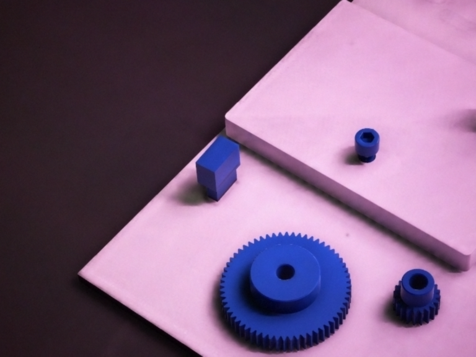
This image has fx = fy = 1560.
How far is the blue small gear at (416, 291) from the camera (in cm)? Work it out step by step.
Actual size ≈ 2.6 cm
Edge pixels: (416, 268), (416, 321)
Apparent size = 321 - 268 = 53 px
Depth = focal length · actual size / apparent size = 1560 · 2.6 / 53 = 76.5 cm
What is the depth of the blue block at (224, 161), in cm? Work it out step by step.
Actual size ≈ 2.7 cm
Edge pixels: (203, 185), (239, 145)
Apparent size = √((239 - 203)² + (185 - 145)²) = 54 px
Depth = focal length · actual size / apparent size = 1560 · 2.7 / 54 = 78.0 cm
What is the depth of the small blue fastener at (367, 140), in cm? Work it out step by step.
Actual size ≈ 1.8 cm
Edge pixels: (367, 128), (367, 163)
Apparent size = 163 - 128 = 35 px
Depth = focal length · actual size / apparent size = 1560 · 1.8 / 35 = 80.2 cm
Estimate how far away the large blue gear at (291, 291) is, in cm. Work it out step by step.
Actual size ≈ 6.2 cm
Edge pixels: (220, 291), (351, 291)
Apparent size = 351 - 220 = 131 px
Depth = focal length · actual size / apparent size = 1560 · 6.2 / 131 = 73.8 cm
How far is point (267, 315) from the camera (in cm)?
73.2
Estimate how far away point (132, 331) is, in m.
0.750
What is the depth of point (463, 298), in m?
0.744
